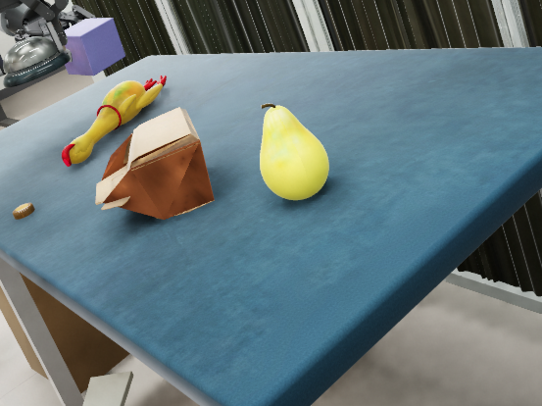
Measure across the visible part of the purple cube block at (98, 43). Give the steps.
True size ~ 8.1 cm
Opposite edges: (71, 53), (119, 37)
Size in pixels = sqrt((119 - 71)**2 + (53 - 37)**2) = 51 px
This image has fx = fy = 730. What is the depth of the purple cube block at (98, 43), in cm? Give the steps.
Depth = focal length * true size / size in pixels = 730 * 8.1 / 51 = 115.9 cm
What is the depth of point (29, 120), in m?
1.605
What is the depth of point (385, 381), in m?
1.513
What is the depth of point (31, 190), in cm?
112.4
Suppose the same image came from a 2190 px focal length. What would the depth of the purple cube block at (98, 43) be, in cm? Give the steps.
Depth = focal length * true size / size in pixels = 2190 * 8.1 / 51 = 347.8 cm
